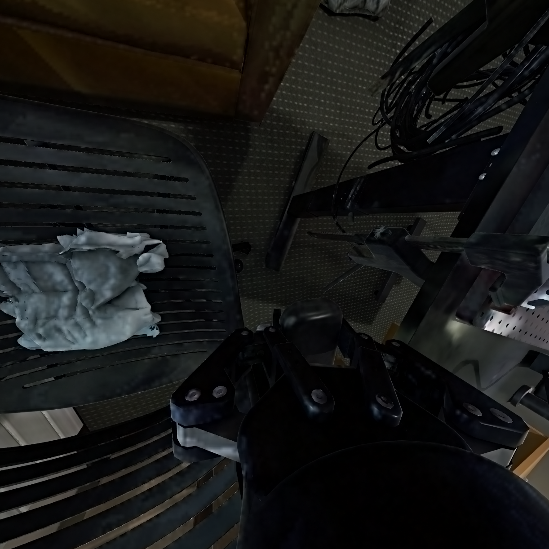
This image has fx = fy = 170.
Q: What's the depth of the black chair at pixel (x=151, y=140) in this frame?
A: 26.3 centimeters
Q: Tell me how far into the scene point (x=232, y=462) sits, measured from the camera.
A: 19.3 centimeters
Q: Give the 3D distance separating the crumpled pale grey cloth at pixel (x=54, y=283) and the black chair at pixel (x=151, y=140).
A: 24.9 centimeters
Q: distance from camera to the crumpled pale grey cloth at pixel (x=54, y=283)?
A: 25.0 centimeters
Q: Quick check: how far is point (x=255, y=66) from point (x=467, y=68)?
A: 38.9 centimeters
